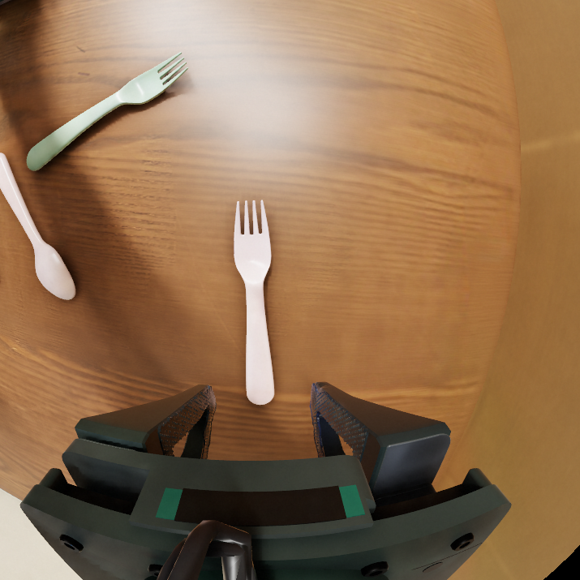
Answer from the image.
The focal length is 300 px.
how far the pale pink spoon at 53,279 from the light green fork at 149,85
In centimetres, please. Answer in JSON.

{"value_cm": 17.1}

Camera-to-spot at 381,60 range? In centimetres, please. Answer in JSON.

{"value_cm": 18.1}

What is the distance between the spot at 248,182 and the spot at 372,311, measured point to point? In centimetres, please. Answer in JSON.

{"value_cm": 13.6}

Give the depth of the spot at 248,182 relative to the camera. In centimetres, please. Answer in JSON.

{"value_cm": 19.7}

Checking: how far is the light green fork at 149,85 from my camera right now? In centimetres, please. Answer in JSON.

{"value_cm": 16.6}

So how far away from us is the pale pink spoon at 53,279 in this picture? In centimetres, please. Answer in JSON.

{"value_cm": 18.7}

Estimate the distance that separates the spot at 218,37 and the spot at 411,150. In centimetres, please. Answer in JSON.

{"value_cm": 17.5}

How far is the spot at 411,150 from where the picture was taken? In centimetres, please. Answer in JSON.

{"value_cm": 20.2}

